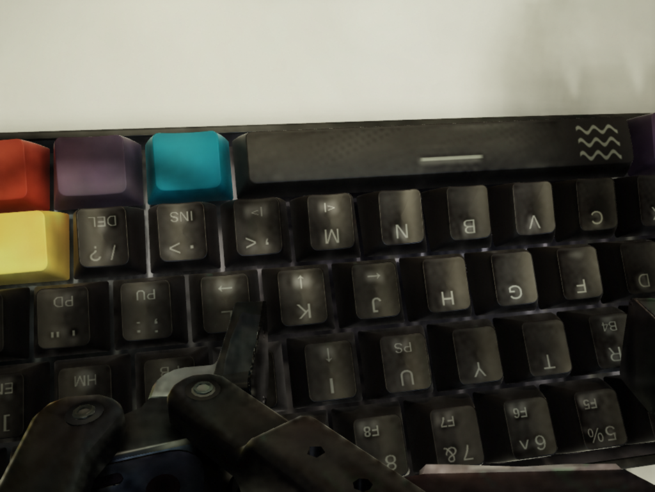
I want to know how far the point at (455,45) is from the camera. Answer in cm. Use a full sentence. The point at (455,45) lies at roughly 21.9 cm from the camera.
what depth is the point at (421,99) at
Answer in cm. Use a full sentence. The scene depth at the point at (421,99) is 21.3 cm.
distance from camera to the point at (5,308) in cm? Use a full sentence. The point at (5,308) appears at a camera distance of 15.2 cm.
